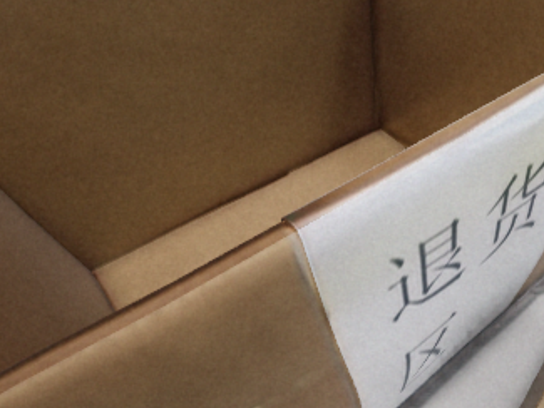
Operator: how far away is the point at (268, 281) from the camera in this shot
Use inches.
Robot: 6.1 inches
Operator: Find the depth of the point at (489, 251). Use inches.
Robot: 9.0 inches
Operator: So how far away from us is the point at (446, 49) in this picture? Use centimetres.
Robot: 46.1 centimetres
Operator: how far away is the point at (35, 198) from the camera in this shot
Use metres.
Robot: 0.502 metres
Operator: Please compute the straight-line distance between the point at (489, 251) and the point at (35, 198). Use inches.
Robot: 17.7 inches
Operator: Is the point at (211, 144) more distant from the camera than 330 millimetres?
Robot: Yes
